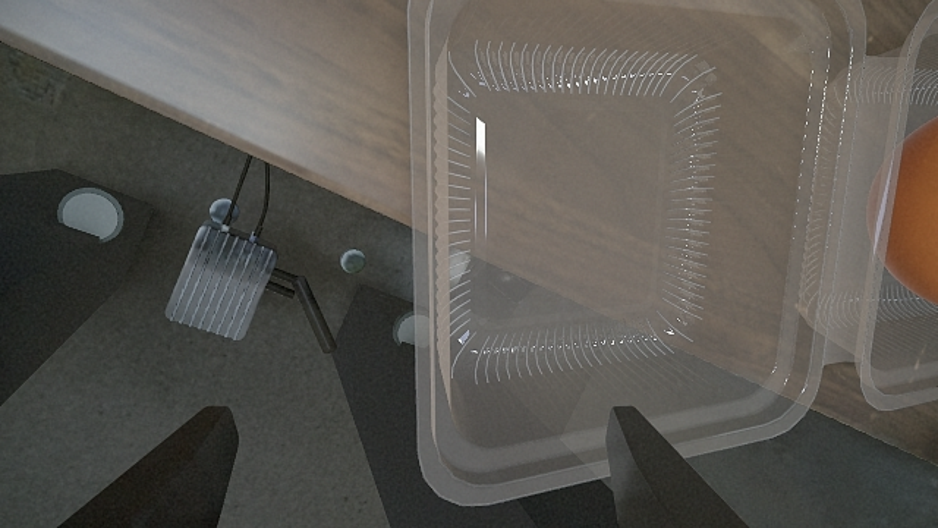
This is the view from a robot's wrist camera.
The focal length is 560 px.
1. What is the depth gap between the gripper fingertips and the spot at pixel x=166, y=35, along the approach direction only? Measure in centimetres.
7 cm
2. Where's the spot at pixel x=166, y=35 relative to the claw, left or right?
left
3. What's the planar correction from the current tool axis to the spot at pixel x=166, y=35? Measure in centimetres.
6 cm to the left, 6 cm up
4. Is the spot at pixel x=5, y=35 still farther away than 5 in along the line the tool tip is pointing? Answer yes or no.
no
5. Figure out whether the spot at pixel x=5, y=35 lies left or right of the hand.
left
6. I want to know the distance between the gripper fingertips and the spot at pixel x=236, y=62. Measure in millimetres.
101 mm
